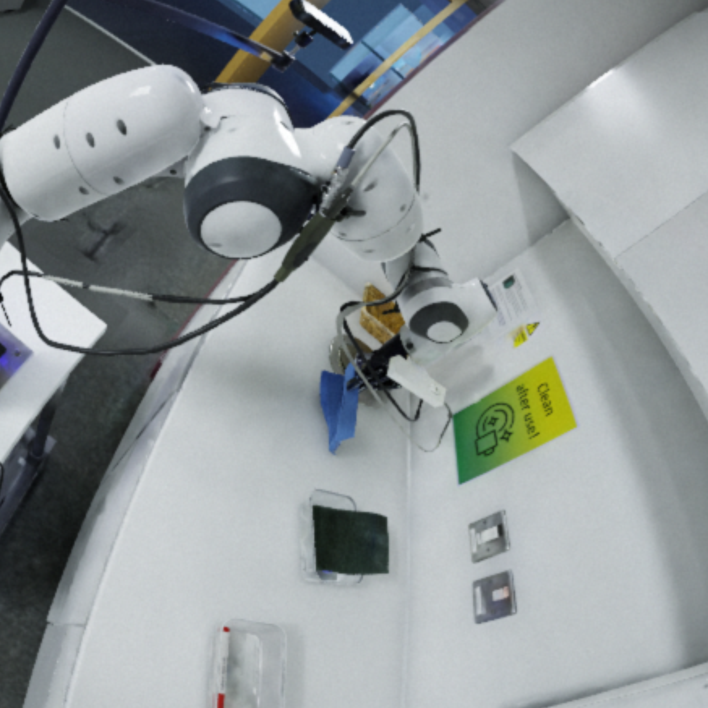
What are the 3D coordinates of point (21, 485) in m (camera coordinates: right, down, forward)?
(-1.024, 0.393, 0.970)

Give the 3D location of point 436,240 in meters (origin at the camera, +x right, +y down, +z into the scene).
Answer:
(0.237, -0.326, 1.167)

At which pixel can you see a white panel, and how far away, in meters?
(690, 128), 0.468 meters

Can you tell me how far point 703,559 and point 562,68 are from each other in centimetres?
107.4

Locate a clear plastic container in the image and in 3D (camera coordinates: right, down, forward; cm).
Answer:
[255, 663], at (-14.4, 44.8, 48.5)

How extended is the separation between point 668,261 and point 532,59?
721mm

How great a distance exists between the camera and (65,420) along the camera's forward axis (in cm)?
126.0

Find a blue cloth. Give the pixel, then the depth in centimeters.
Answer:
[337,412], 89.9 centimeters

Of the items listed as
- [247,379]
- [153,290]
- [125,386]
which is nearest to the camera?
[247,379]

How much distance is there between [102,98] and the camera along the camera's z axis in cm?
25.6

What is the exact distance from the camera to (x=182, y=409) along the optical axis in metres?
0.657

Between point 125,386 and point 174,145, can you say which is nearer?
point 174,145

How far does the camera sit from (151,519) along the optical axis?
1.694ft

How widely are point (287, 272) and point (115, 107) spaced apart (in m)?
0.212

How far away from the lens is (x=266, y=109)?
13.71 inches

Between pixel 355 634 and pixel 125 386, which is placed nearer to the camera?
pixel 355 634

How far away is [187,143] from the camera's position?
12.12 inches

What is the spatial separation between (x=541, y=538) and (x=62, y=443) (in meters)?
1.469

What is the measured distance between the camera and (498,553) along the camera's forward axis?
2.223ft

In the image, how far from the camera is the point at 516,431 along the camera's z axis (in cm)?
82.5
